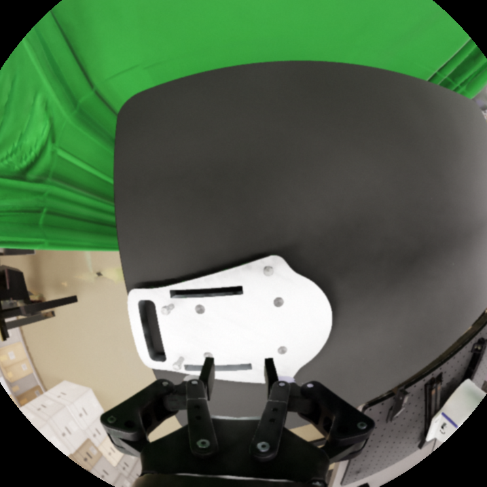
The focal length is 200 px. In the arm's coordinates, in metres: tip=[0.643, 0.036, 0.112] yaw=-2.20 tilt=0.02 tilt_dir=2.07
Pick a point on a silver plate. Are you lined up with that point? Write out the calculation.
Silver plate: pixel (273, 308)
Spot straight below the gripper: (242, 330)
Error right in the image ~ 0.038 m
Error up in the image ~ 0.029 m
Image right, in the arm's axes = (cos(yaw), sin(yaw)) = (cos(-2.20), sin(-2.20)) = (-0.589, -0.808)
Image up, in the arm's axes = (-sin(yaw), cos(yaw)) = (0.808, -0.589)
Move = error right * image right + error up * image up = 0.038 * (-0.589, -0.808) + 0.029 * (0.808, -0.589) = (0.001, -0.048) m
New position = tip + move = (0.643, 0.036) + (0.001, -0.048) = (0.644, -0.012) m
Distance to move = sqrt(0.001**2 + (-0.048)**2) = 0.048 m
Lined up (within 0.02 m)? 0.048 >= 0.02, so no
